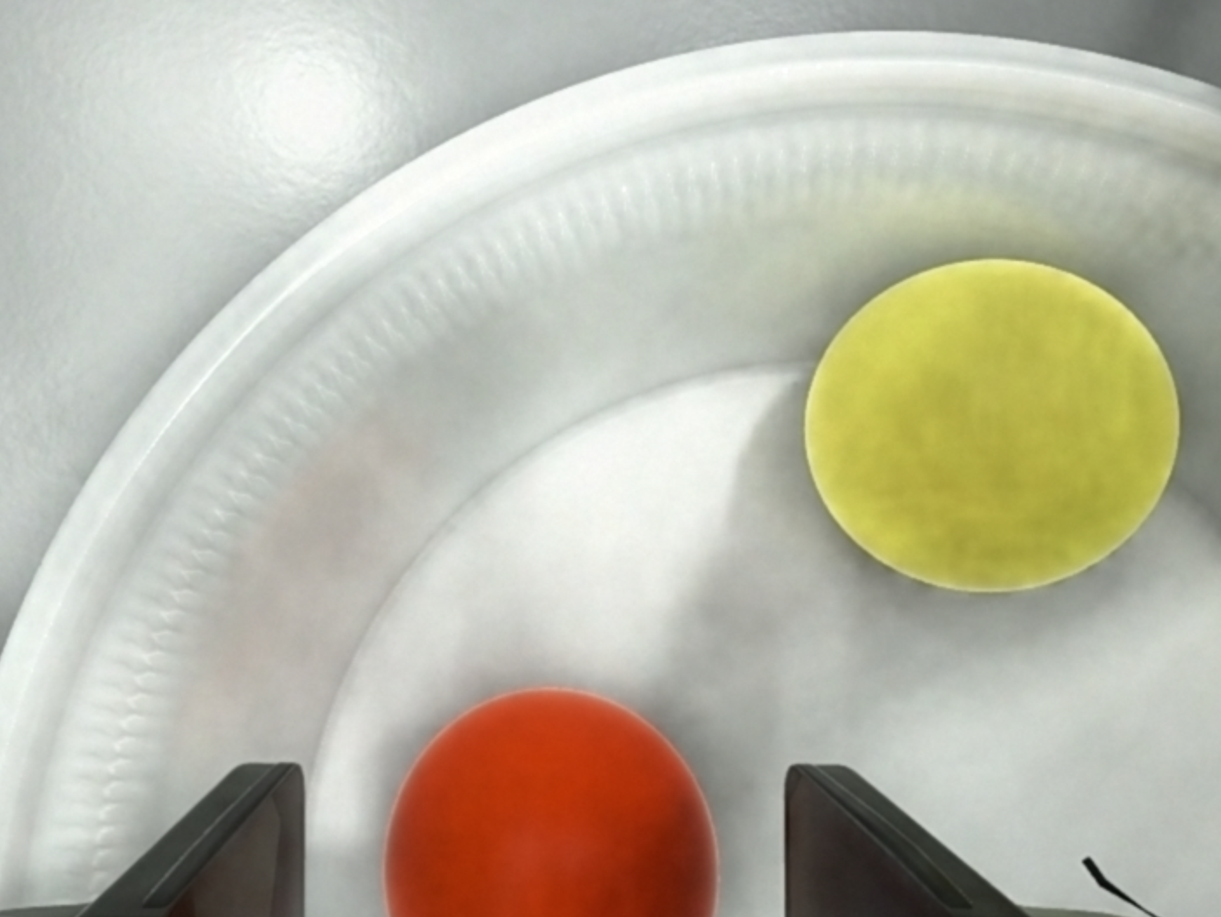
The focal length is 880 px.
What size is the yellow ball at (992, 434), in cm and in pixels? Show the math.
Actual size ~ 3.7 cm
Edge pixels: (992, 259), (992, 591)
Apparent size = 591 - 259 = 332 px
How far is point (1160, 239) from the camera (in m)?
0.11
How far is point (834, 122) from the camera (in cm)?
10.7
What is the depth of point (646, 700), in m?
0.13
